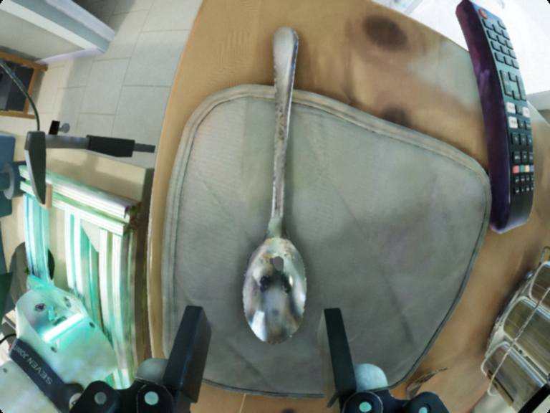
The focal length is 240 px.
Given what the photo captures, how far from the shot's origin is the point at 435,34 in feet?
0.356

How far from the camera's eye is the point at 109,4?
0.814 m

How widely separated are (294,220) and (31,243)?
432mm

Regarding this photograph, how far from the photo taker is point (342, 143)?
11.2cm

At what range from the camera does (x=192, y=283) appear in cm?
12.6

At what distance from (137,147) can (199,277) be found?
0.418 metres

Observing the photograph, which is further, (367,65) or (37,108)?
(37,108)

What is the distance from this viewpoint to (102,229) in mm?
231

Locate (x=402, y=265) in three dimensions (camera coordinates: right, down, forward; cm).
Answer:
(7.7, 3.5, 12.4)

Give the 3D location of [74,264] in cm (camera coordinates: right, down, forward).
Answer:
(-29.6, 8.5, 25.1)

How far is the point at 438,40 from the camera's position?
109mm

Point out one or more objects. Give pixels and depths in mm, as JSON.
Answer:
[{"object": "black remote control", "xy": [507, 186], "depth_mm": 102}, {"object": "silver spoon", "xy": [276, 311], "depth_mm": 121}]

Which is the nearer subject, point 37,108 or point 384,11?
point 384,11

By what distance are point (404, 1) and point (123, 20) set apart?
154.2 centimetres

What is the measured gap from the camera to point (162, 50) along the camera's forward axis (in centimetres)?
89.6

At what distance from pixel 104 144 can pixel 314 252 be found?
38.0cm

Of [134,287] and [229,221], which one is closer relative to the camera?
[229,221]

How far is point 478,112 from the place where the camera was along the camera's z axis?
11.8cm
